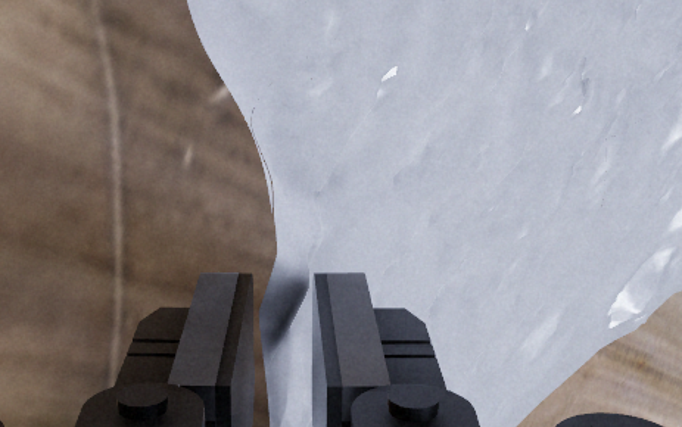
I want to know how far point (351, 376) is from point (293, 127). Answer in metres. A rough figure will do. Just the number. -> 0.05
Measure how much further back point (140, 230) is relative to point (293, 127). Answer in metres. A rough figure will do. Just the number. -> 0.03
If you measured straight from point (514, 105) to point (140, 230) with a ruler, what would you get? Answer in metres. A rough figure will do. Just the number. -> 0.09
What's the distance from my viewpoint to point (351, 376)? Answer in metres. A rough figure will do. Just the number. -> 0.12
